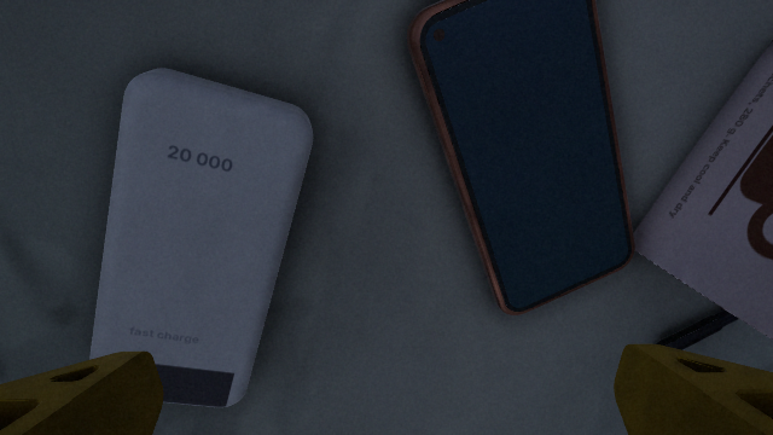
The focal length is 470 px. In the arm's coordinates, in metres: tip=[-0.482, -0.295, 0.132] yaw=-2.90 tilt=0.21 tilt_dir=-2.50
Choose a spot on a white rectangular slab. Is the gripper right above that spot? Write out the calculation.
White rectangular slab: pixel (173, 154)
Where the gripper would land: (332, 177)
Error right in the picture ≈ -0.058 m
Error up in the picture ≈ 0.023 m
Picture right, in the arm's axes = (cos(yaw), sin(yaw)) = (cos(-2.90), sin(-2.90)) = (-0.971, -0.239)
Picture up, in the arm's axes = (-sin(yaw), cos(yaw)) = (0.239, -0.971)
Move = error right × picture right + error up × picture up = -0.058 × (-0.971, -0.239) + 0.023 × (0.239, -0.971) = (0.062, -0.008) m
Target = tip + move = (-0.482, -0.295) + (0.062, -0.008) = (-0.420, -0.303) m
Distance to move = √(0.062² + (-0.008)²) = 0.063 m
Lined up (within 0.02 m)? 0.063 ≥ 0.02, so no
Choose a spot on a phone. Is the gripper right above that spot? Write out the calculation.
Phone: pixel (544, 139)
Where the gripper would land: (332, 177)
Error right in the picture ≈ 0.097 m
Error up in the picture ≈ 0.013 m
Picture right, in the arm's axes = (cos(yaw), sin(yaw)) = (cos(-2.90), sin(-2.90)) = (-0.971, -0.239)
Picture up, in the arm's axes = (-sin(yaw), cos(yaw)) = (0.239, -0.971)
Move = error right × picture right + error up × picture up = 0.097 × (-0.971, -0.239) + 0.013 × (0.239, -0.971) = (-0.091, -0.036) m
Target = tip + move = (-0.482, -0.295) + (-0.091, -0.036) = (-0.573, -0.331) m
Distance to move = √((-0.091)² + (-0.036)²) = 0.098 m
Lined up (within 0.02 m)? 0.098 ≥ 0.02, so no
